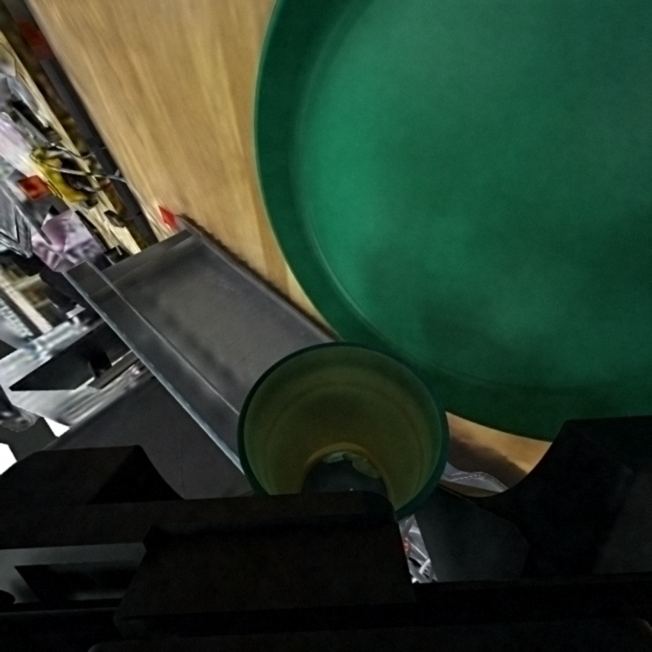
camera proximity the point at [594, 368] vs the point at [222, 374]: The point at [594, 368]
depth of the point at [294, 383]: 138 mm
distant one of the dark green cup at pixel [410, 418], the gray bin at pixel [195, 296]: The gray bin
